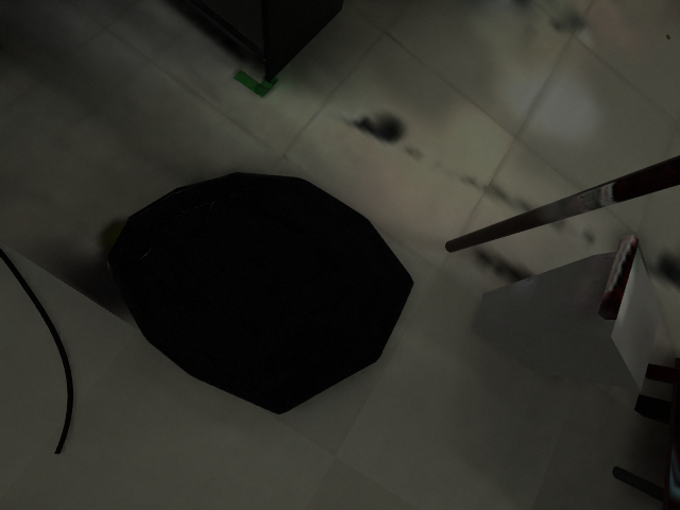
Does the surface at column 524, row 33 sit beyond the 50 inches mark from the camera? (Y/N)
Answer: N
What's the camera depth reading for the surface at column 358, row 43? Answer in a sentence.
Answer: The z-distance from the camera to the surface at column 358, row 43 is 26.4 inches.
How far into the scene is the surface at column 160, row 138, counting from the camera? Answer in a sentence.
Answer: The surface at column 160, row 138 sits 21.6 inches from the camera.
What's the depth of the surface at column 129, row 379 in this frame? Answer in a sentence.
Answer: The surface at column 129, row 379 lies at roughly 18.8 inches from the camera.
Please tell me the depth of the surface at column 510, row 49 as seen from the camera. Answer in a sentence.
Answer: In camera coordinates, the surface at column 510, row 49 has a depth of 30.1 inches.
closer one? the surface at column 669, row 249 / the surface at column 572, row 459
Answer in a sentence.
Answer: Of the surface at column 669, row 249 and the surface at column 572, row 459, the lower depth value goes to the surface at column 572, row 459.
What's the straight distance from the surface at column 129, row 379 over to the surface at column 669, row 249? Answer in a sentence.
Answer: A straight line from the surface at column 129, row 379 to the surface at column 669, row 249 would be 49.1 inches long.
